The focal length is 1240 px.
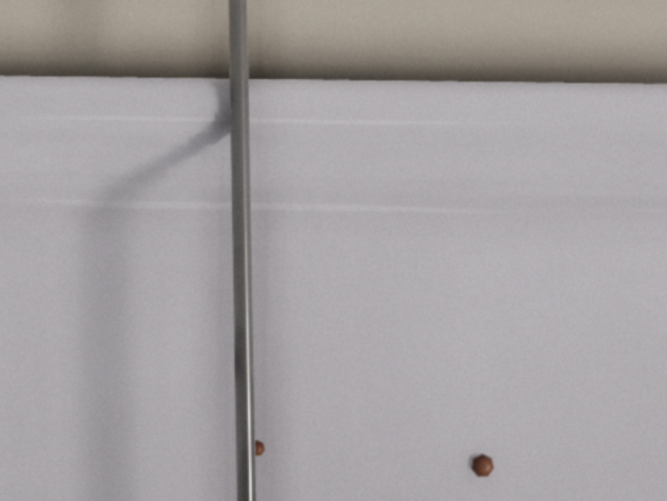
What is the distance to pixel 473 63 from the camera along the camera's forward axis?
0.614ft

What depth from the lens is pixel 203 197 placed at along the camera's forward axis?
0.587ft

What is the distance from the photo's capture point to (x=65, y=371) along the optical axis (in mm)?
178

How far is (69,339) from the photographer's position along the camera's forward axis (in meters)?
0.18

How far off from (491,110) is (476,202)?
1.8cm

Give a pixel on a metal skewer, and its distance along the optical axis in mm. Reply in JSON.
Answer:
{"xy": [241, 390], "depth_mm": 162}

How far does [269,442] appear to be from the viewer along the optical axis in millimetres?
180

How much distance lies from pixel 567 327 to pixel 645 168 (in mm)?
25

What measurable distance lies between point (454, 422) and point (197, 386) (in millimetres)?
37

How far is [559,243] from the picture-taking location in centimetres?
18.4

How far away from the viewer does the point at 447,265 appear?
182 millimetres

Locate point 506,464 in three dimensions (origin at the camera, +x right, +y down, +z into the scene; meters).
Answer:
(0.025, 0.031, 0.182)

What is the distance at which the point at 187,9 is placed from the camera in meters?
0.18

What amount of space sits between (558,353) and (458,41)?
0.05 metres

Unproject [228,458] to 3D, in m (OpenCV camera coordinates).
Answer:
(-0.015, 0.030, 0.179)
